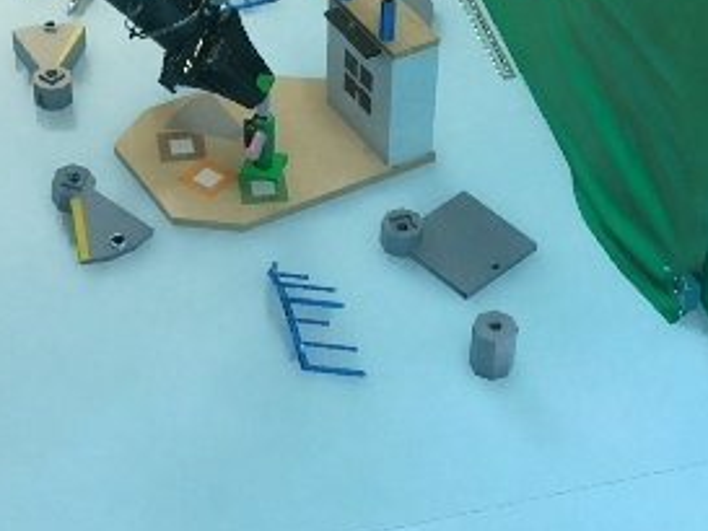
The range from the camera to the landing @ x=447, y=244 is 193 cm.
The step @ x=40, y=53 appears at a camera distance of 211 cm.
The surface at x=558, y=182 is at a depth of 203 cm.
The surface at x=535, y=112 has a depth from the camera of 211 cm.
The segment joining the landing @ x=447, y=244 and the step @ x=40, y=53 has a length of 49 cm.
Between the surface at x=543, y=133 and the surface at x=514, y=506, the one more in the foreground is the surface at x=514, y=506.
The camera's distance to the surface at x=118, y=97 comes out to 210 cm.
